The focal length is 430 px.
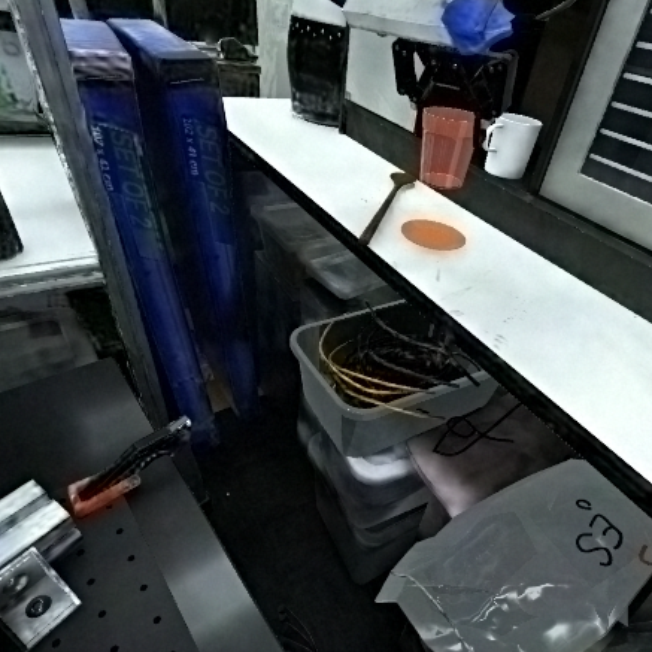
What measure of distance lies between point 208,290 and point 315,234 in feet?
0.962

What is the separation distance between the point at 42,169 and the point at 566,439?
1.167m

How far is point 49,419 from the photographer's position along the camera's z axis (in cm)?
45.0

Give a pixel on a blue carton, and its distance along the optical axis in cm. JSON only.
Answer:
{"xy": [196, 202], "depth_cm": 92.1}

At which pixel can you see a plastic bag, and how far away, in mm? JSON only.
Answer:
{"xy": [509, 575], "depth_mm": 342}

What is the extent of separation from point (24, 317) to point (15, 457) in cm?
97.9

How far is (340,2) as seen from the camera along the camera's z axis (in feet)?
1.436

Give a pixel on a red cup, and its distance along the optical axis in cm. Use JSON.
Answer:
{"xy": [455, 149], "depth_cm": 50.0}

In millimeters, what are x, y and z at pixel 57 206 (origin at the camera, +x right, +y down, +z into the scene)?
(-495, -228, 918)

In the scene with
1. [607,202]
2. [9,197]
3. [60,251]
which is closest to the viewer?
[607,202]

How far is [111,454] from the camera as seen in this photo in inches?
16.53

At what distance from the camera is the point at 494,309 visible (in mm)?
498

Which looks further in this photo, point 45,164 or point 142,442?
point 45,164

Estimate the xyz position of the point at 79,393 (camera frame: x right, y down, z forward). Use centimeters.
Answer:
(-23.9, 6.9, 47.8)

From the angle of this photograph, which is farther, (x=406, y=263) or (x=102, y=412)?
(x=406, y=263)

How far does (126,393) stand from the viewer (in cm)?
47.9

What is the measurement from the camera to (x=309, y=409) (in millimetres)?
1202

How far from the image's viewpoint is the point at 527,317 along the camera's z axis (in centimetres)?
48.9

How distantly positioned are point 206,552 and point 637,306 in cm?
56.3

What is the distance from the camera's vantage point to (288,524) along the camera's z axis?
46.62 inches
